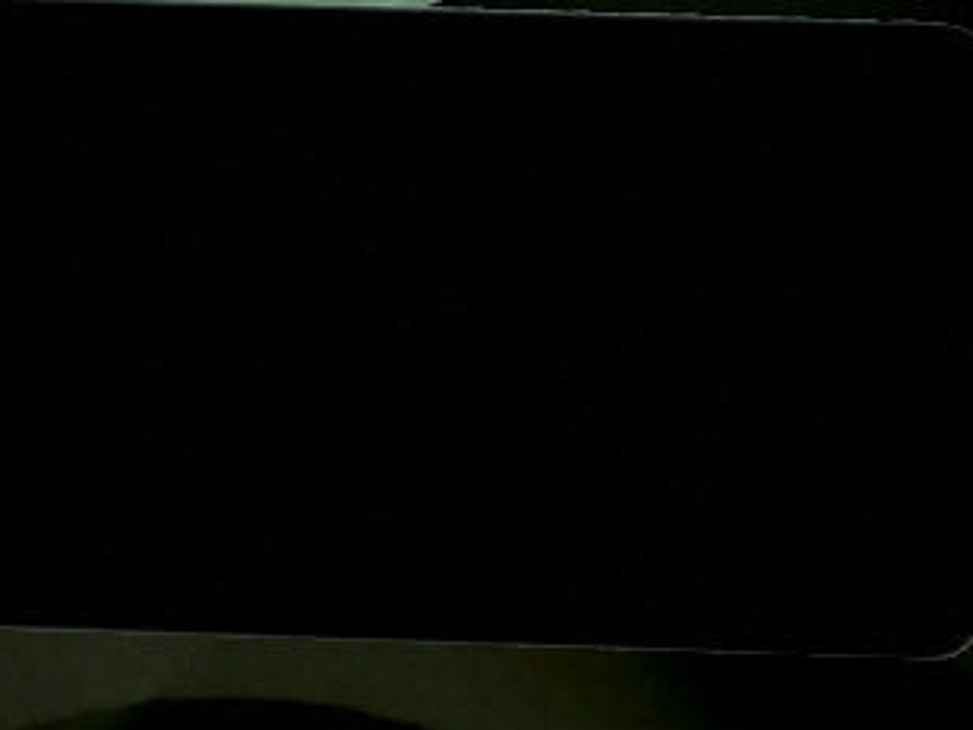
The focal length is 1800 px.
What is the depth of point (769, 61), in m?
0.071
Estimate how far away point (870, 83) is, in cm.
7.1
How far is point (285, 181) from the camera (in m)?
0.071
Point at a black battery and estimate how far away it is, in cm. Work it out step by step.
Pixel: (450, 257)
Endpoints: (414, 644), (433, 7)
Apparent size = sqrt((433 - 414)^2 + (644 - 7)^2) = 637 px
Physical size ≈ 2.5 cm
Depth = focal length * physical size / apparent size = 1800 * 2.5 / 637 = 7.1 cm
